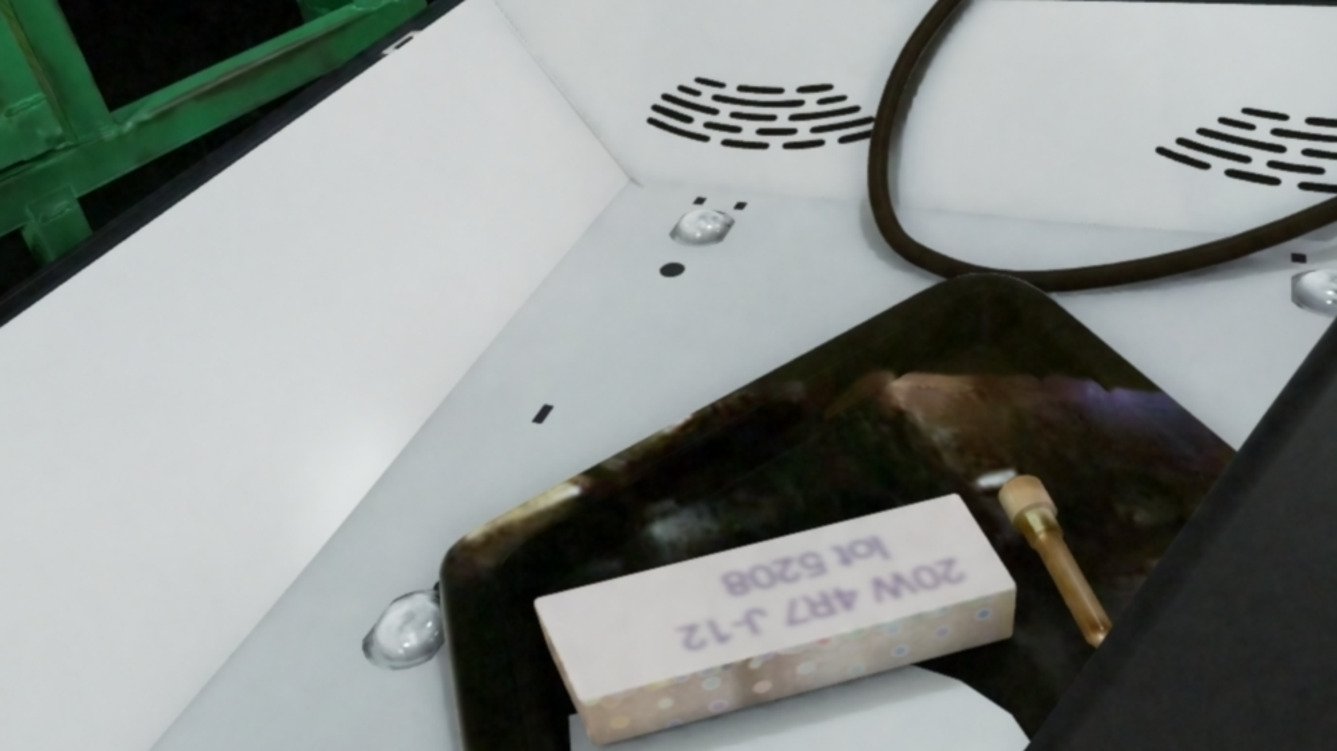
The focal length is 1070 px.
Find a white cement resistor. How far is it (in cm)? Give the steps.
Pixel: (824, 621)
Edge pixels: (560, 674), (998, 558)
Size in the image = sqrt((998 - 560)^2 + (674 - 558)^2) = 453 px
True size ≈ 7.4 cm
Distance from the camera = focal length * true size / size in the image = 1070 * 7.4 / 453 = 17.5 cm
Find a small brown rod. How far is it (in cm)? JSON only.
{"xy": [1040, 528], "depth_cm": 18.9}
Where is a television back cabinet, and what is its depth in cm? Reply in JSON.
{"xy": [11, 299], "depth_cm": 24.9}
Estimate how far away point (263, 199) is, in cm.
29.0
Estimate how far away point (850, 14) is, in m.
0.334
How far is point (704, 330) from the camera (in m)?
0.269
